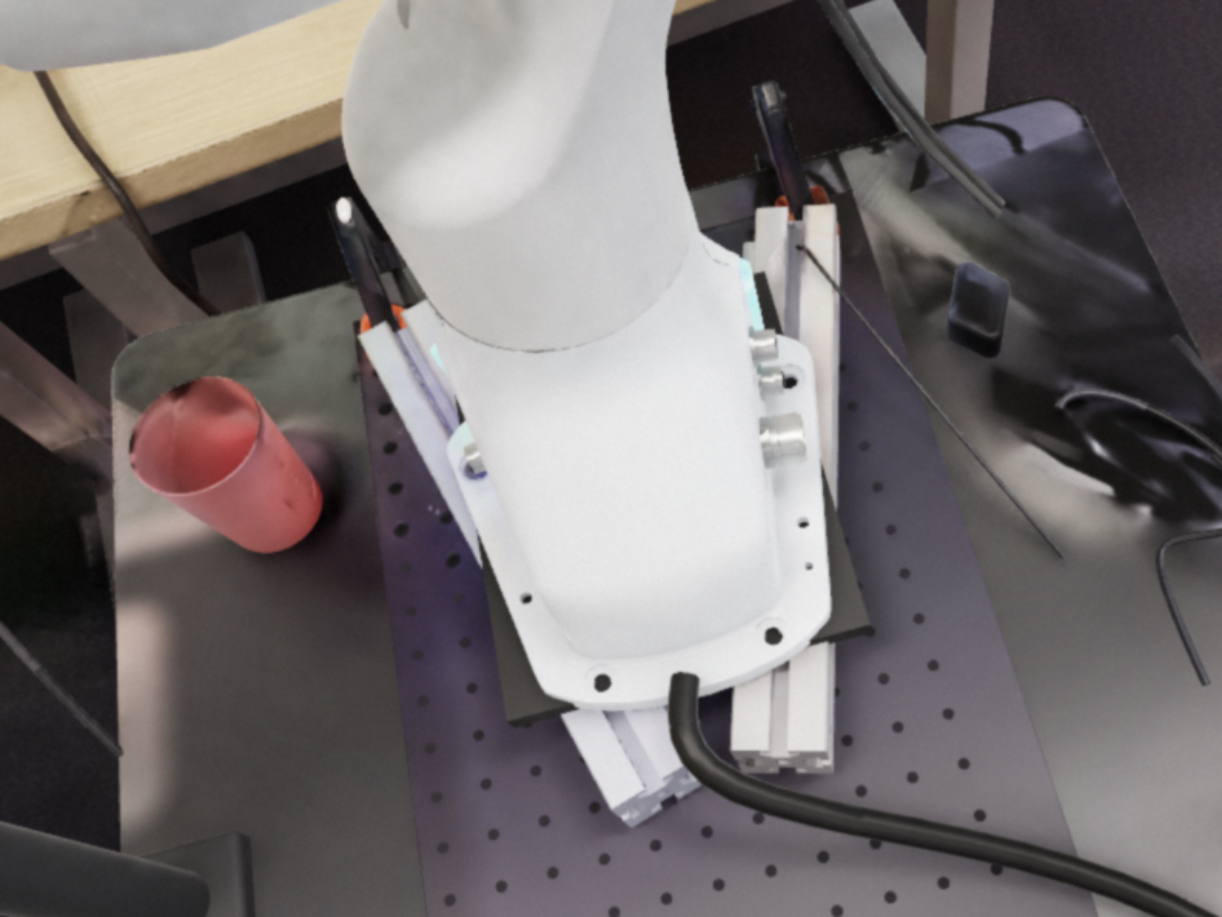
- open gripper how much for the red cup at column 222, row 461?
- Approx. 6.7cm.
- distance the red cup at column 222, row 461 and the black cable at column 91, row 153
- Approx. 22.8cm.
